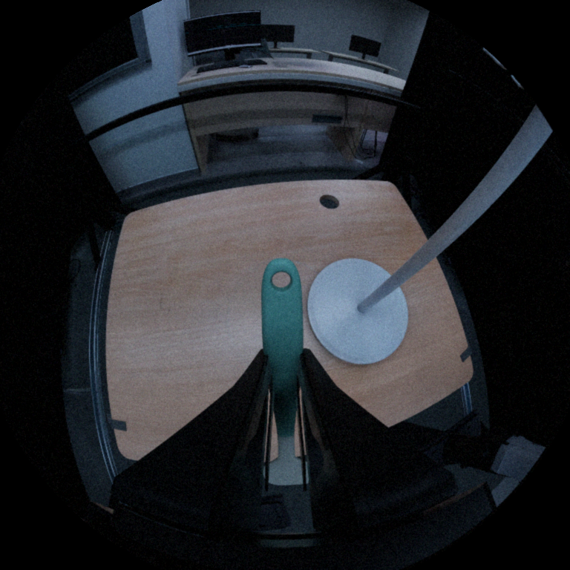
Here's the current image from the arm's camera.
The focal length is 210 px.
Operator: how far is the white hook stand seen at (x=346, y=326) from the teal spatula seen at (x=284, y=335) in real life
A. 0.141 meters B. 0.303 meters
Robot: B
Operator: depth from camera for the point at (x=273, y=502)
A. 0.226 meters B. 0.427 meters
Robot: A
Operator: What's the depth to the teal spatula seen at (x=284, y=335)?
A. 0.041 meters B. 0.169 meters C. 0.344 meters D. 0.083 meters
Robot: D
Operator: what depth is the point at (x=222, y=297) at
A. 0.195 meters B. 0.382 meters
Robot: B
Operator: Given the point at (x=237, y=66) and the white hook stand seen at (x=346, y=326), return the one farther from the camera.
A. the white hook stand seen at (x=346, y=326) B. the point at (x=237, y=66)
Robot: B
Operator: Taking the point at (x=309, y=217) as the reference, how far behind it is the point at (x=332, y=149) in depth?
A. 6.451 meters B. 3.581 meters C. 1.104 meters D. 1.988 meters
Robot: C
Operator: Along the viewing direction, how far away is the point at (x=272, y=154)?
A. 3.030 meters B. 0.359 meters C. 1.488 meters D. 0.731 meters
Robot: C
